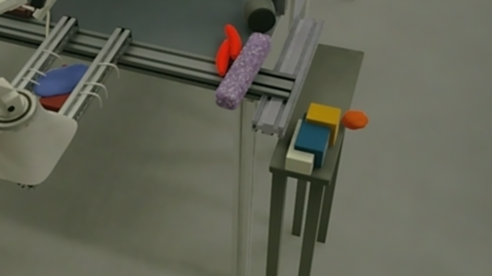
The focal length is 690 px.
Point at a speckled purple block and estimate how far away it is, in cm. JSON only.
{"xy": [236, 82], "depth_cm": 122.4}
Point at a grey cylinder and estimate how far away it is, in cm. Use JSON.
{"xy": [258, 18], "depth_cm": 133.6}
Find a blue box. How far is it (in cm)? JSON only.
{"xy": [304, 141], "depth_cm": 119.6}
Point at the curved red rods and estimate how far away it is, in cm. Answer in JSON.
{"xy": [225, 49], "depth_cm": 130.8}
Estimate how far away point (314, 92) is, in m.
1.343
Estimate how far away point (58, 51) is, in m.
1.354
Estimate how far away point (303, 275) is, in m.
1.469
